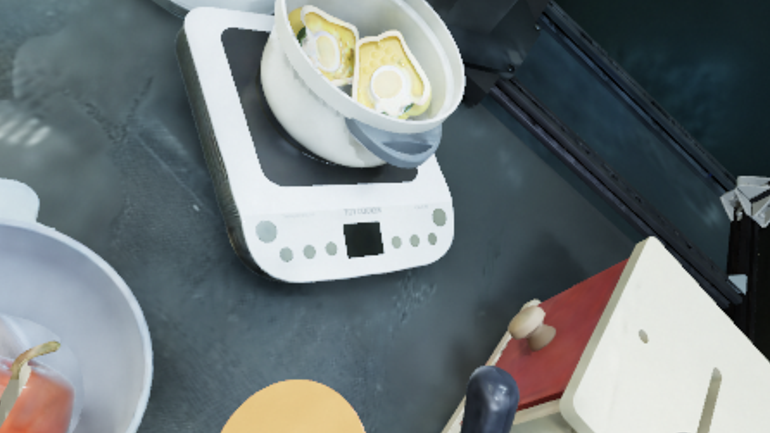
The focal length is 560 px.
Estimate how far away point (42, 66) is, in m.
0.313
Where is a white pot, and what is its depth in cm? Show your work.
Location: (337, 119)
Edges: (274, 24), (452, 112)
Size in pixels = √((452 - 274)² + (112 - 24)²) = 199 px
True size ≈ 11.2 cm
Distance from the camera = focal length · true size / size in pixels = 560 · 11.2 / 199 = 31.5 cm
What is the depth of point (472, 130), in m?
0.478
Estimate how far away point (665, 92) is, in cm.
62.5
